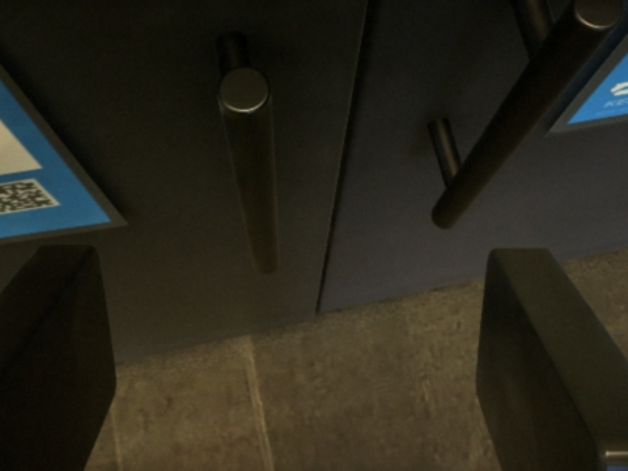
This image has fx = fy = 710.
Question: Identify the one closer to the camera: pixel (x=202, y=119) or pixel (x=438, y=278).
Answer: Pixel (x=202, y=119).

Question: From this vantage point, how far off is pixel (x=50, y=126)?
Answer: 21.6cm.

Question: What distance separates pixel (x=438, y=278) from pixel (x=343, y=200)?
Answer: 30.3cm.

